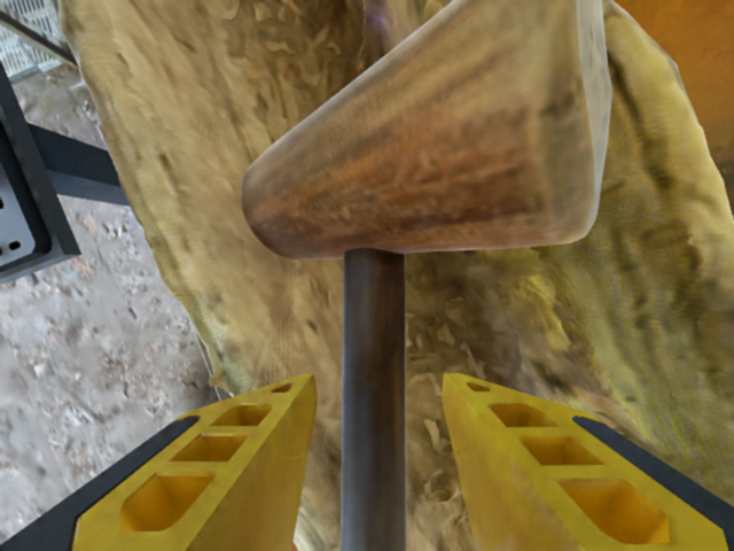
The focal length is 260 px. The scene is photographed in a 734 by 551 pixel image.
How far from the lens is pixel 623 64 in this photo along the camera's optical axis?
69 mm

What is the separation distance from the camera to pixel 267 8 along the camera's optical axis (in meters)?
0.155

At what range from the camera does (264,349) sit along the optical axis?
0.113m

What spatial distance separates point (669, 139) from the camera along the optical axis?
67 mm

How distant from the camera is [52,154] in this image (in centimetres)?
23.4

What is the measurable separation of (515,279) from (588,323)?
0.033 meters

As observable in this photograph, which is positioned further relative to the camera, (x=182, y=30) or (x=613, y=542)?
(x=182, y=30)

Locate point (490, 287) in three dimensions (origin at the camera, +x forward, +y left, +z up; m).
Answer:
(0.141, -0.067, -0.007)

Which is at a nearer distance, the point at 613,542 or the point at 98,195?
the point at 613,542

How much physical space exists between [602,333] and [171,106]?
200 millimetres

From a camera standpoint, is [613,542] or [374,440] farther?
[374,440]

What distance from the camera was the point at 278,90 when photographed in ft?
0.510

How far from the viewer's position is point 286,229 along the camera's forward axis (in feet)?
0.340

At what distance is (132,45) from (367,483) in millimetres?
199

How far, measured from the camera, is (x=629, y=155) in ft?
0.237

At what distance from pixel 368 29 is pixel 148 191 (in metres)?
0.130

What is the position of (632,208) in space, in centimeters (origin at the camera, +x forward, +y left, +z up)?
(7.5, -7.7, 1.9)

